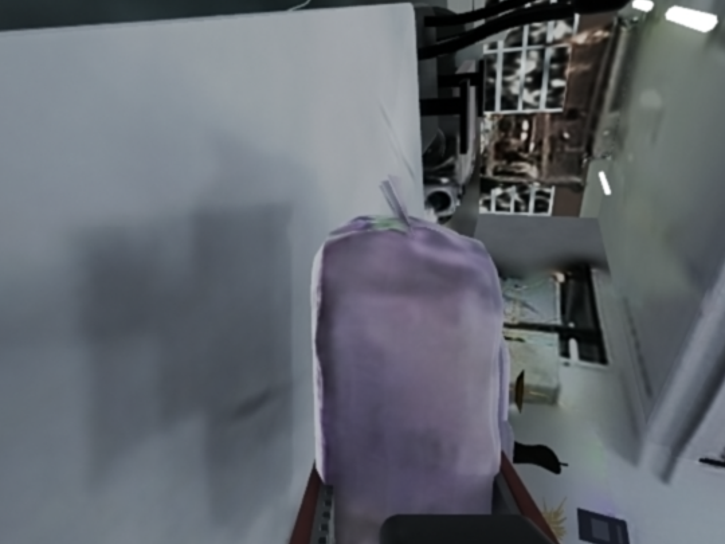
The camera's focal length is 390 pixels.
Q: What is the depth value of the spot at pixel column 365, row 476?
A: 0.115 m, roughly.
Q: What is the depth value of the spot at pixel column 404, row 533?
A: 0.054 m, roughly.
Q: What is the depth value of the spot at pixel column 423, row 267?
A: 0.104 m, roughly.
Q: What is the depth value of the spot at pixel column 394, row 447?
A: 0.113 m, roughly.
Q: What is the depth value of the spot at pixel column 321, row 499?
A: 0.113 m, roughly.
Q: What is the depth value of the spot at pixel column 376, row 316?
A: 0.107 m, roughly.
